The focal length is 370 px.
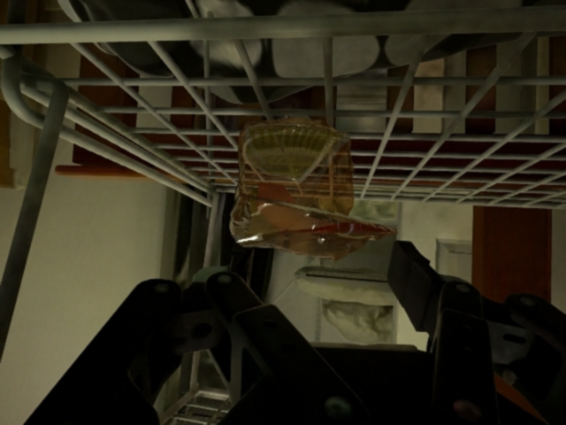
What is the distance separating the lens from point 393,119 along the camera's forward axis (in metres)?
0.154

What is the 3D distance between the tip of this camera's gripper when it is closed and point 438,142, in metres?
0.078

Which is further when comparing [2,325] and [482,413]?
[2,325]

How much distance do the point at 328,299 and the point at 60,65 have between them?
4.724 feet

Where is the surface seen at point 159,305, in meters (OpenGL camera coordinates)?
(-0.034, -0.026, -0.102)

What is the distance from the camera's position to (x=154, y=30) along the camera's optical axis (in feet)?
0.355

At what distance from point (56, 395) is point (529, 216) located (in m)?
0.497

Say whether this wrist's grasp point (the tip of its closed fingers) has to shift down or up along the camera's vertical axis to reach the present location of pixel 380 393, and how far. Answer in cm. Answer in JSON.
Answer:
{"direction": "down", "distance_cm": 2.3}

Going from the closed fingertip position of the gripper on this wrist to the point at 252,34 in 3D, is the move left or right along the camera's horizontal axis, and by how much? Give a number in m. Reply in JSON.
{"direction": "left", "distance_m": 0.026}

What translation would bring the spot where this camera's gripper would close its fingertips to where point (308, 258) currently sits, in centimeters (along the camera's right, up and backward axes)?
(12.7, -24.8, -194.3)

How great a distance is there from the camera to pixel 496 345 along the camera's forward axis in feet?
0.389

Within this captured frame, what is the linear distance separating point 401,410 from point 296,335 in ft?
0.088

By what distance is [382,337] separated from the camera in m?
1.466

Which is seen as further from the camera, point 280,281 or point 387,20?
point 280,281

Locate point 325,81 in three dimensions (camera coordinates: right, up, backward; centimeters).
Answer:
(1.5, 4.5, -12.9)

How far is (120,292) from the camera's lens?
1.351 m

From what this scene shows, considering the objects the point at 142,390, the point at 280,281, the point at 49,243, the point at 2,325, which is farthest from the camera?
the point at 280,281

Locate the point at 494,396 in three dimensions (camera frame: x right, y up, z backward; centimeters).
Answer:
(4.3, -3.7, -7.6)

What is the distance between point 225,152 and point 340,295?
3.714 feet

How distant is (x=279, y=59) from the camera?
1.154 feet

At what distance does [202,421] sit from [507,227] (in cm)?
39.1

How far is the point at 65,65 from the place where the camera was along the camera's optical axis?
4.724 ft

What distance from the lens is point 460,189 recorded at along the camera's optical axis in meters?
0.275

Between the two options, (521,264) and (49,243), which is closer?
(521,264)

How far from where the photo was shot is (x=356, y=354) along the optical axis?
0.093 metres

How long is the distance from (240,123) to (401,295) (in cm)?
40.7

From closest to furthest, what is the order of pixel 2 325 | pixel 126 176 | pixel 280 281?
1. pixel 2 325
2. pixel 126 176
3. pixel 280 281
